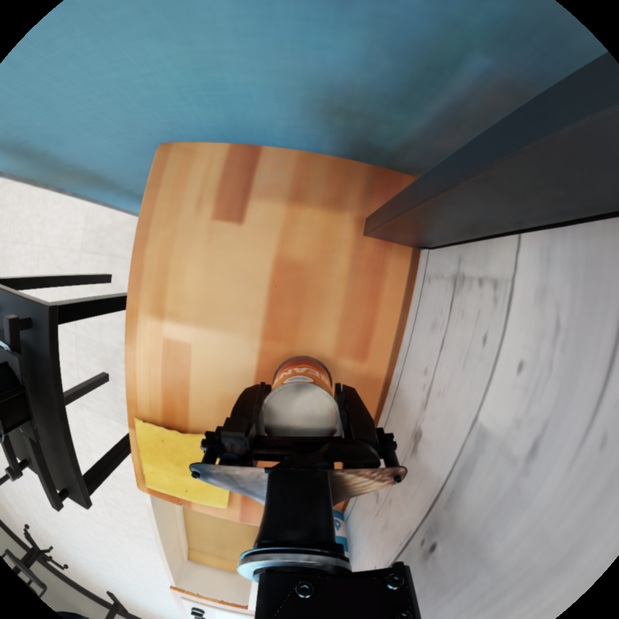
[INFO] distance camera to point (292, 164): 20.6 cm
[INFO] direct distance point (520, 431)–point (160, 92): 26.3 cm
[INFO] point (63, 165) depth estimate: 23.5 cm
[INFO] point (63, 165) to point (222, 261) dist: 32.6 cm
